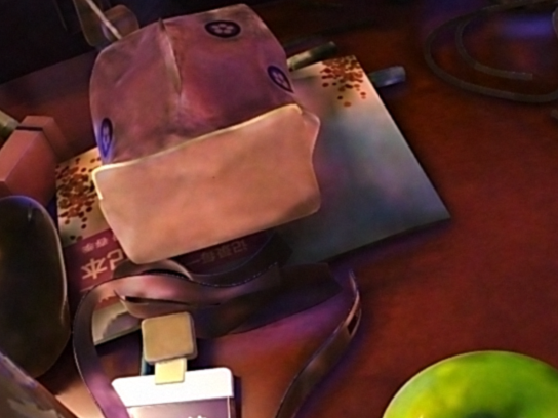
What's the depth of point (137, 106) in this frame? A rough figure will do. Tell me briefly. About 30 centimetres from the camera.
how much deeper in the frame is point (43, 122) than point (184, 263)
A rough figure will do. Answer in a sentence. Depth difference is 6 centimetres.
How far is point (52, 270) from where the picture was taken? A rough figure will do. Tell me briefly. About 30 centimetres.
Give me the difference in range between point (66, 144) and point (190, 72), the first being farther. A rough figure will do. Tell me briefly. About 9 centimetres.
